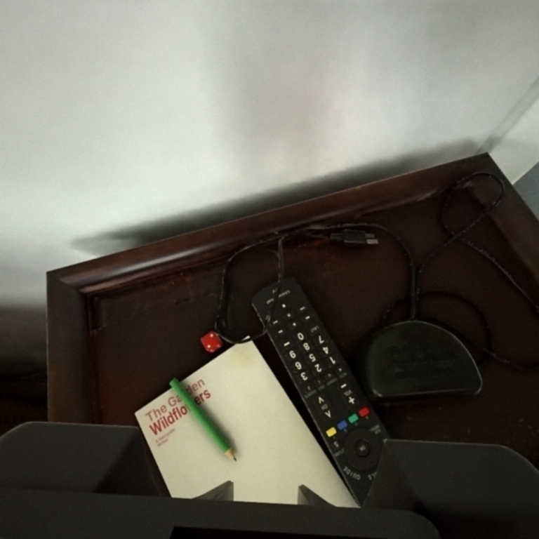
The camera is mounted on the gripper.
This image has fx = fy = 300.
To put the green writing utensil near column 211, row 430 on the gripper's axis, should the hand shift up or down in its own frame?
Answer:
down
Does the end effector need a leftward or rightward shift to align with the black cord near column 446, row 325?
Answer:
right
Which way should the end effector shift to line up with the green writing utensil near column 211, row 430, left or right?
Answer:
left
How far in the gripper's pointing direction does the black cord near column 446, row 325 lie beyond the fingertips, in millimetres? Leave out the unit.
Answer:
161
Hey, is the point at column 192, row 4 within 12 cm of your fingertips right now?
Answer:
no
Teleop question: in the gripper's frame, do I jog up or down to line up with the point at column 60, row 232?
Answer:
up
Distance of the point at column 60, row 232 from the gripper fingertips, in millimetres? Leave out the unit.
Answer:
325
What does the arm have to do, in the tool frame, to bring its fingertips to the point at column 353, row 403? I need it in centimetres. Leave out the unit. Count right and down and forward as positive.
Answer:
(+6.9, +4.3, +11.5)
